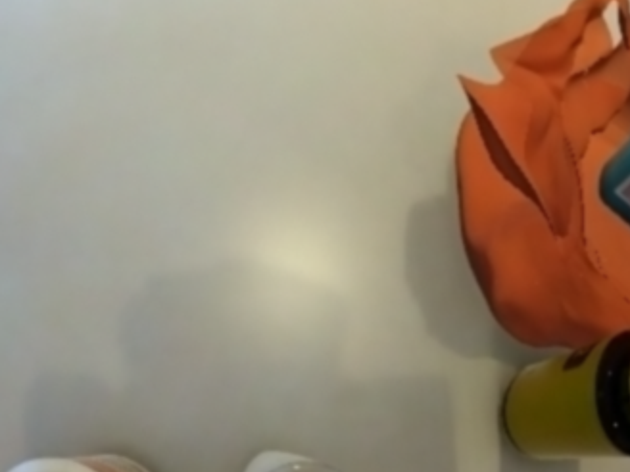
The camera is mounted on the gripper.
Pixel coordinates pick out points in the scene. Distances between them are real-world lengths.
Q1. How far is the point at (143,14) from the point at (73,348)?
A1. About 0.236 m.

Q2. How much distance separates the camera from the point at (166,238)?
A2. About 0.237 m.

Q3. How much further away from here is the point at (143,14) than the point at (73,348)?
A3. About 0.097 m.

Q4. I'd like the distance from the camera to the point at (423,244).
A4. About 0.253 m.

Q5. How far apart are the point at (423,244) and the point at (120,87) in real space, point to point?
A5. About 0.204 m.

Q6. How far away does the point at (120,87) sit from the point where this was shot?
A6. About 0.275 m.

